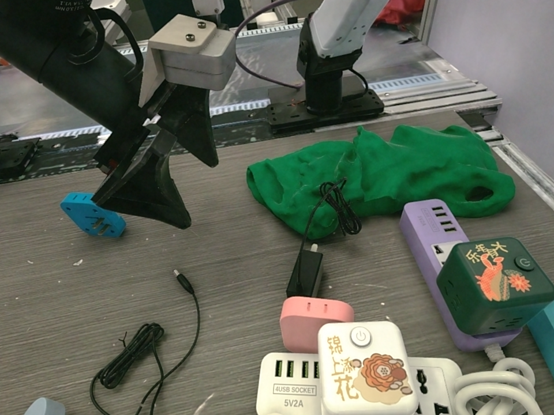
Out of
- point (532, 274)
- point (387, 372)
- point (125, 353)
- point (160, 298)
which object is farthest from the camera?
point (160, 298)

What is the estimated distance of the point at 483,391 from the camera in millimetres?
203

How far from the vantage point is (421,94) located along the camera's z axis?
0.570 m

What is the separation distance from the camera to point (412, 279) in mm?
324

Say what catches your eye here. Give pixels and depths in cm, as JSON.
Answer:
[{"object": "blue plug adapter", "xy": [96, 221], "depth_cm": 38.5}, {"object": "dark green cube plug", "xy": [474, 302], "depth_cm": 22.1}]

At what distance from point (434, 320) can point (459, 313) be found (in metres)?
0.054

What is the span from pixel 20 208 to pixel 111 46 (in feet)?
1.195

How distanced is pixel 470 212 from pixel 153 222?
0.404 meters

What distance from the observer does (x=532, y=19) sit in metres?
0.446

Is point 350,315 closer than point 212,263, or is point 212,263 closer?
point 350,315

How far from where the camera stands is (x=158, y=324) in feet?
1.029

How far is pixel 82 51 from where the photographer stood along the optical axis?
228 mm

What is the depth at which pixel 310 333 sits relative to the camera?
0.796ft

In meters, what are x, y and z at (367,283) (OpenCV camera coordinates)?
(0.098, 0.082, 0.328)

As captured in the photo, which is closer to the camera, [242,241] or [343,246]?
[343,246]

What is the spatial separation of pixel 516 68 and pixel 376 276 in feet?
1.471

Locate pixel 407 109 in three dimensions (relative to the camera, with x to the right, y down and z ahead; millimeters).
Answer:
(235, -176, 542)

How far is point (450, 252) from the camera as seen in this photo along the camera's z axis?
0.810 feet
